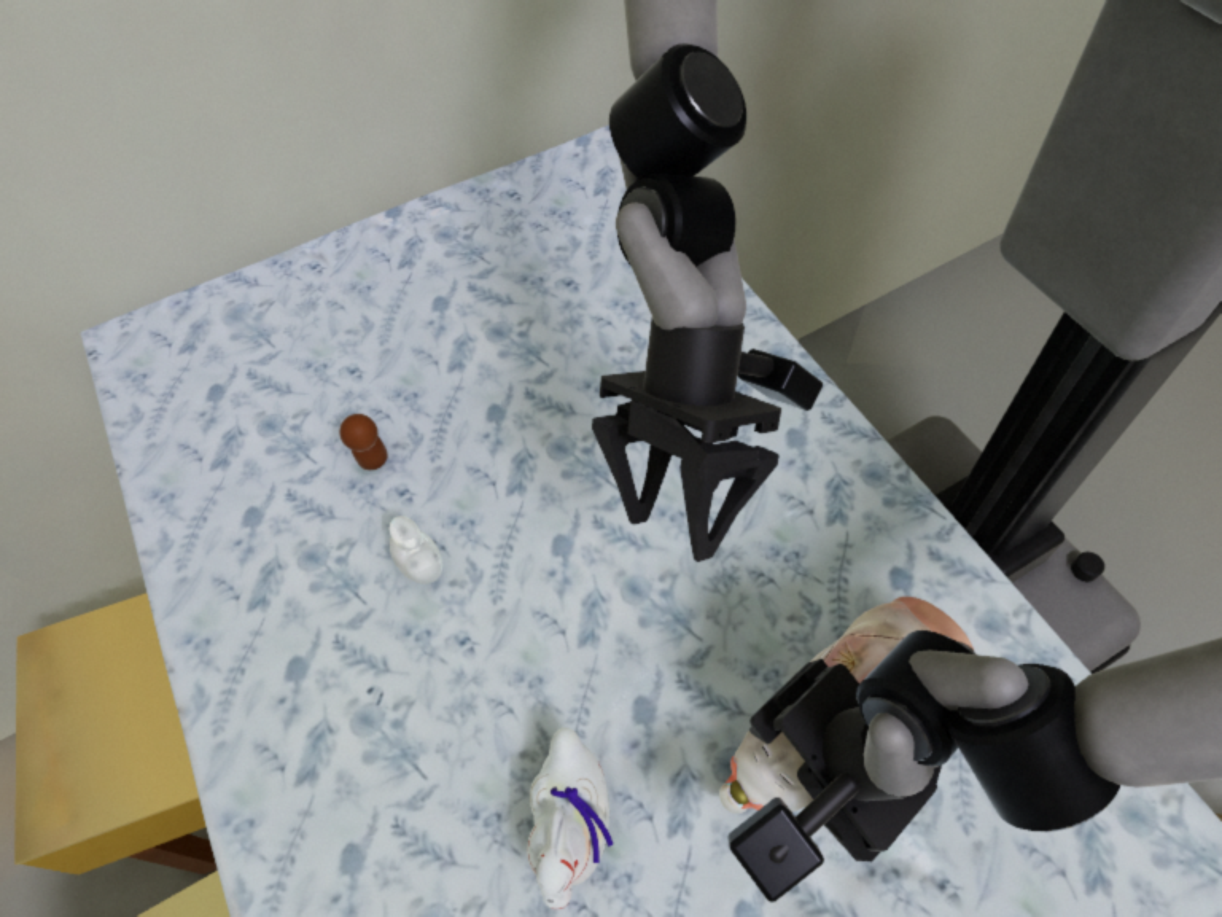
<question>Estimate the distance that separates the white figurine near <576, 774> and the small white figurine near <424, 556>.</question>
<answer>23.9 centimetres</answer>
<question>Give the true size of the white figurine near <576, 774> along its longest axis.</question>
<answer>11.6 centimetres</answer>
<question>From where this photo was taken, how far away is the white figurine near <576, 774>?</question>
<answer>63.7 centimetres</answer>
